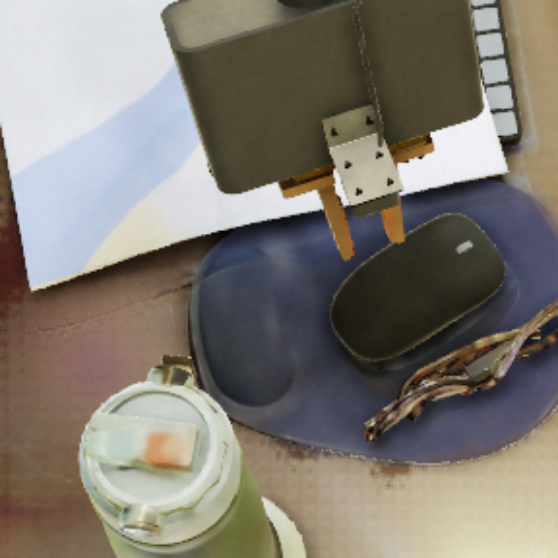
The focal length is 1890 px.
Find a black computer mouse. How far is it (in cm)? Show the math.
Location: (413, 301)
Edge pixels: (337, 336), (490, 239)
Size in pixels = √((490 - 337)² + (336 - 239)²) = 181 px
Real size ≈ 10.9 cm
Depth = focal length × real size / size in pixels = 1890 × 10.9 / 181 = 113.8 cm
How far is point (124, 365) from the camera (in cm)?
111.7
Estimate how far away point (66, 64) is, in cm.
119.5
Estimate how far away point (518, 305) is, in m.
1.13
